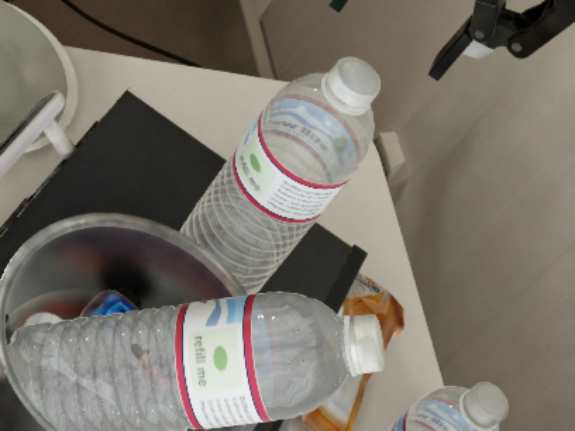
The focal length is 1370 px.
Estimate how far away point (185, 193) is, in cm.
90.3
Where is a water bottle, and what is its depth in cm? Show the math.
Pixel: (93, 392)
Edge pixels: (174, 307), (191, 429)
Span in pixels = sqrt((191 - 174)^2 + (429 - 307)^2) = 123 px
Real span: about 6.1 cm
Depth = focal length * real span / span in pixels = 1370 * 6.1 / 123 = 67.9 cm
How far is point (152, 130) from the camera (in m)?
0.926
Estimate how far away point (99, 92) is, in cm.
120.8
